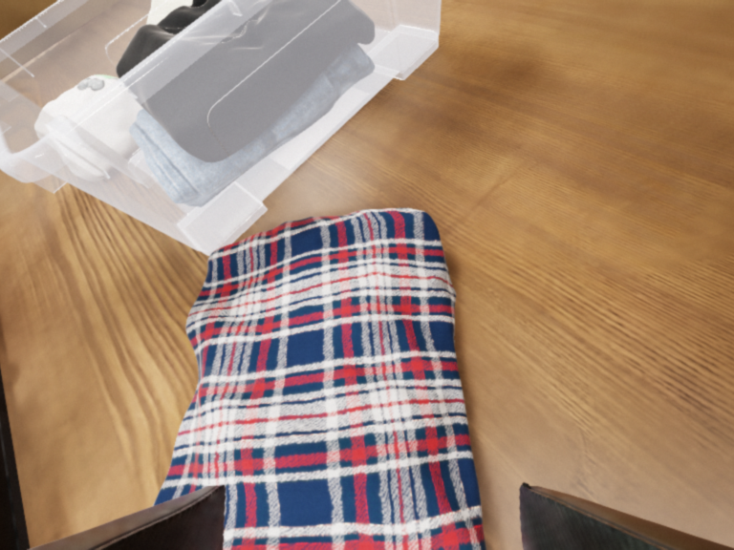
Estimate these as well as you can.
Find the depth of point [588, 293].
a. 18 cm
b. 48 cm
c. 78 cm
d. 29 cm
a

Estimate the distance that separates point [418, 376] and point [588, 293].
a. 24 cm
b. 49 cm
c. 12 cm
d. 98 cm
c

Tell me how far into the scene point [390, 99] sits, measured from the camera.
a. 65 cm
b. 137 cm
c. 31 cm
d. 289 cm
c

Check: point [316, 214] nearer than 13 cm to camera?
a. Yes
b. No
b

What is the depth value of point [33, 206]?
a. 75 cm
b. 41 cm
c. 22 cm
b

